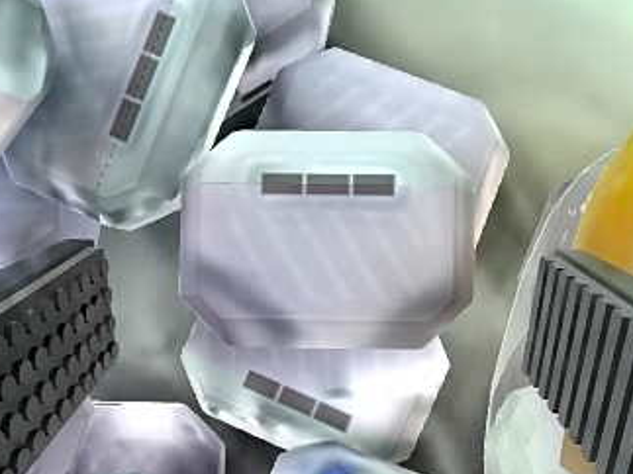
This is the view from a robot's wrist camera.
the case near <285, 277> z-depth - 0.102m
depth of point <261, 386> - 0.119m
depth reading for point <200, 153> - 0.117m
